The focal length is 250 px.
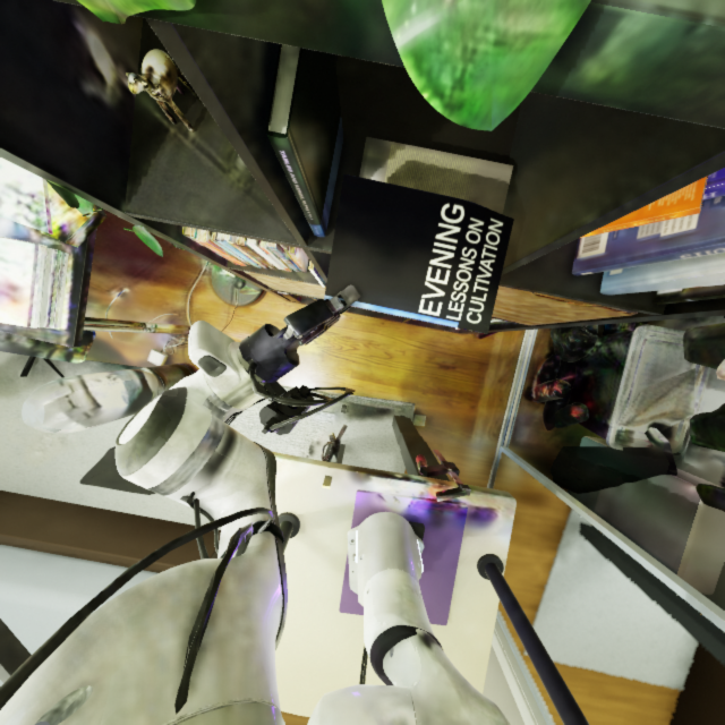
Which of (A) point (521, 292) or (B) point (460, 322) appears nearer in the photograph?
(B) point (460, 322)

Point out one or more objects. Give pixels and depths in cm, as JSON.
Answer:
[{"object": "animal figurine", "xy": [161, 69], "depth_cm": 37.6}, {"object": "book", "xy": [401, 275], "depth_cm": 34.1}]

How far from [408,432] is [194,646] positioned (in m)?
1.251

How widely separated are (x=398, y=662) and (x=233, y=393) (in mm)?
458

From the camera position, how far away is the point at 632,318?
1.768 ft

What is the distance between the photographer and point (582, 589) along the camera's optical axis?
3.091ft

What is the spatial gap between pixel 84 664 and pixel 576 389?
2026 mm

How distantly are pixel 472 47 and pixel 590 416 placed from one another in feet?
5.999

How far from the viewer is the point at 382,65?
44.5 cm

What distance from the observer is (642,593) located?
766 millimetres

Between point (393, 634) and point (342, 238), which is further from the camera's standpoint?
point (393, 634)

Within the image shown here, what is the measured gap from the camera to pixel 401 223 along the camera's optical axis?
329 millimetres

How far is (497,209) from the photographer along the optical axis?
0.414 m

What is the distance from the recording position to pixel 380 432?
5.293 feet

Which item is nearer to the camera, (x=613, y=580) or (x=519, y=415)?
(x=613, y=580)

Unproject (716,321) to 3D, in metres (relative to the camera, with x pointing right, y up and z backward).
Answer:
(1.717, 0.201, -1.220)

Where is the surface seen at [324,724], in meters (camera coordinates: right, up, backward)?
(-0.043, -0.405, -0.282)

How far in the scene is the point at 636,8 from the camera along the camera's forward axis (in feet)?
0.337
